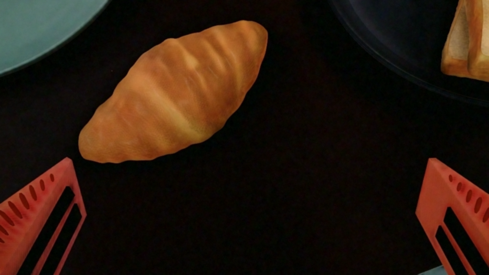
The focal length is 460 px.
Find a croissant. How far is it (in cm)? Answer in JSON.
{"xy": [139, 115], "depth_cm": 28.5}
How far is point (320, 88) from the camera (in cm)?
31.6
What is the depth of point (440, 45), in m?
0.31
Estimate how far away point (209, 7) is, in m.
0.36
